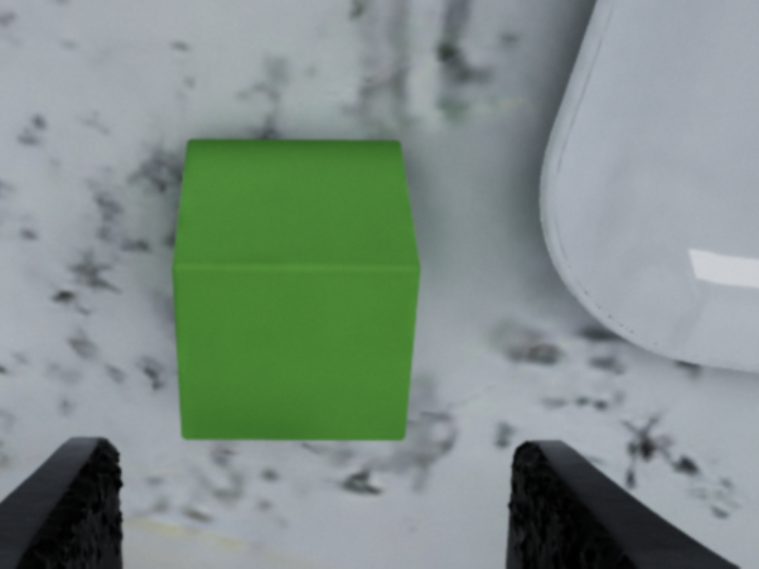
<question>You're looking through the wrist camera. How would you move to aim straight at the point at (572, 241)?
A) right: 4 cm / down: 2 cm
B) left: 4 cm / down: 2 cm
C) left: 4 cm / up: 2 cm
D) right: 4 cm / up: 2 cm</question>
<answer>D)</answer>
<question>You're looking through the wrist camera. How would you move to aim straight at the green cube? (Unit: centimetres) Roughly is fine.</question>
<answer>right: 0 cm / up: 2 cm</answer>
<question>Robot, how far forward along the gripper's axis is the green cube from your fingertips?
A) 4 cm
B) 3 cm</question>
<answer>B)</answer>
